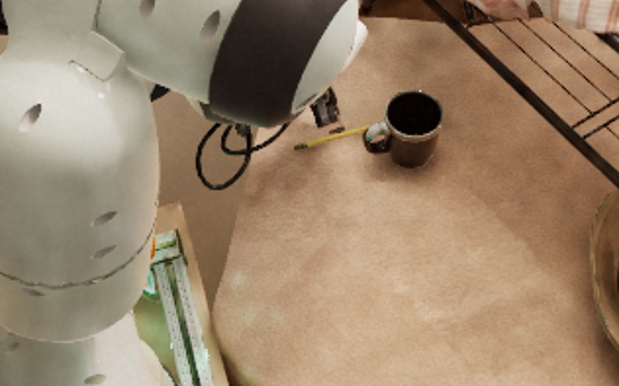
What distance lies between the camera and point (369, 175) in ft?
3.566

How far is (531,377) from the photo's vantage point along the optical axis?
95.1cm

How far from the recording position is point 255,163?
3.619 ft

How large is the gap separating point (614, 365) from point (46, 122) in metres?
0.780

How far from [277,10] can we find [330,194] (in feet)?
2.364

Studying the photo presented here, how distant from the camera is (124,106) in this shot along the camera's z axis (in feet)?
1.268

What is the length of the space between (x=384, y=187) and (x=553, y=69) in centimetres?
30.6

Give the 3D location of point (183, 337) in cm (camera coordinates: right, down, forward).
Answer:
(-15.3, 17.4, 98.7)

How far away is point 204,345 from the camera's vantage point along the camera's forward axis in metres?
0.993

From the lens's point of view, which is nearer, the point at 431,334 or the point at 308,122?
the point at 431,334

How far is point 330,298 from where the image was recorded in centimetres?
100.4

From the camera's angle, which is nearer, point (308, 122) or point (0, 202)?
point (0, 202)

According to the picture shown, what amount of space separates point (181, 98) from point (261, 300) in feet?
3.974

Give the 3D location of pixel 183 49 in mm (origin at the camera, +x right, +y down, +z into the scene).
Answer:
(-60, -68, 375)

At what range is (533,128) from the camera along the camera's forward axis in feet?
3.645

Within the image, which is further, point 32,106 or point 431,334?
point 431,334

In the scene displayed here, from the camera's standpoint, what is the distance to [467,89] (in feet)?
3.765
